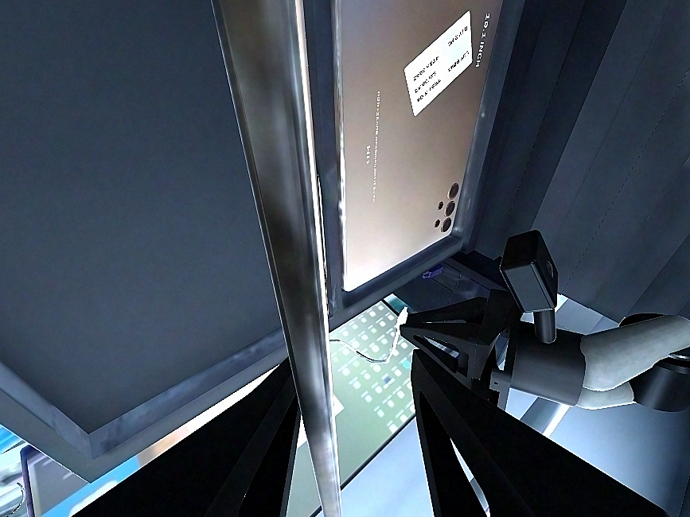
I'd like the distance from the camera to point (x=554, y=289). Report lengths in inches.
About 7.8 in from the camera.
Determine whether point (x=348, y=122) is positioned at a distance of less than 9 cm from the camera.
no
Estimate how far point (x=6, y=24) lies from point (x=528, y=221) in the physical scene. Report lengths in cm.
I'd say 41.6 cm.
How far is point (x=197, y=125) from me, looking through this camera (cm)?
Its depth is about 17.4 cm.
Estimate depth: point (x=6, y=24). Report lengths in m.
Roughly 0.122 m from the viewpoint.
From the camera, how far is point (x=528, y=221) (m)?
Point (x=528, y=221) sits about 0.359 m away.
